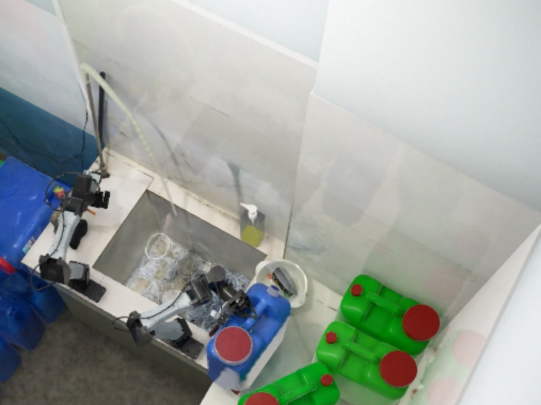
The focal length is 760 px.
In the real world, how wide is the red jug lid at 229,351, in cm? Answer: roughly 11cm
